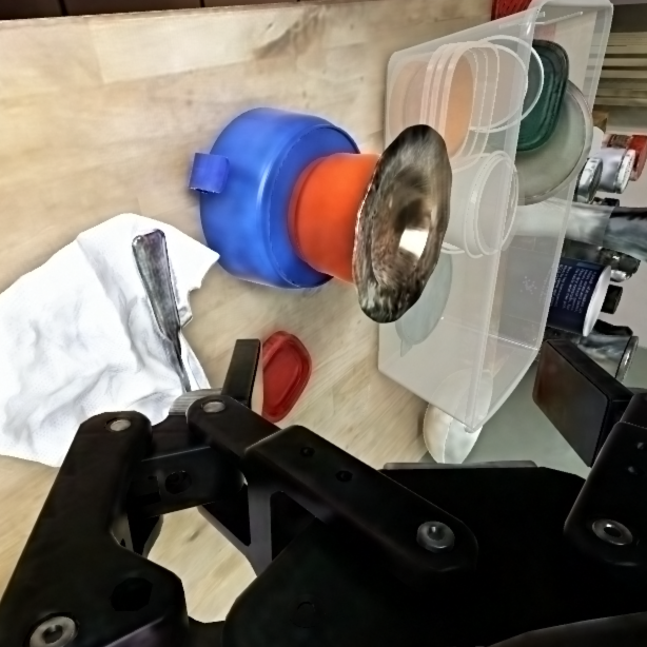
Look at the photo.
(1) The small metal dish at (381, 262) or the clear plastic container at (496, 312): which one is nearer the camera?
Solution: The small metal dish.
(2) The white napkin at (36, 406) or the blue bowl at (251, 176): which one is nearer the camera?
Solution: The white napkin.
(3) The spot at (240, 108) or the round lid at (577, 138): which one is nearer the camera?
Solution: The spot at (240, 108).
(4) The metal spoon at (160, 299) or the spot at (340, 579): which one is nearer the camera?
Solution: The spot at (340, 579).
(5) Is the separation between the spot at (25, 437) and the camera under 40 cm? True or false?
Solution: True.
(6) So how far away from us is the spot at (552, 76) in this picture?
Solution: 47.0 cm.
